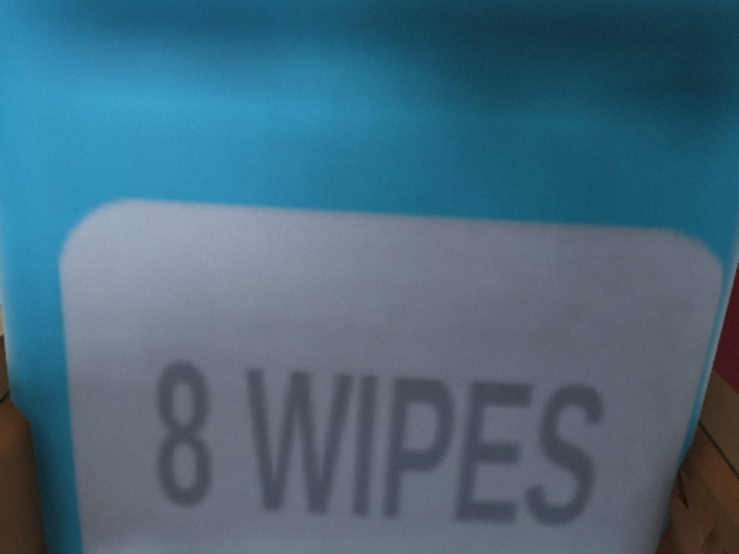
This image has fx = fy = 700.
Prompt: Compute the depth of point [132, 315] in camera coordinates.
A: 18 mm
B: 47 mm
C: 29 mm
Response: B: 47 mm

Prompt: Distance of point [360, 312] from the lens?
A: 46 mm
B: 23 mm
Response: A: 46 mm

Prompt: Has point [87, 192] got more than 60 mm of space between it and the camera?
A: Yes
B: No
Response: B: No

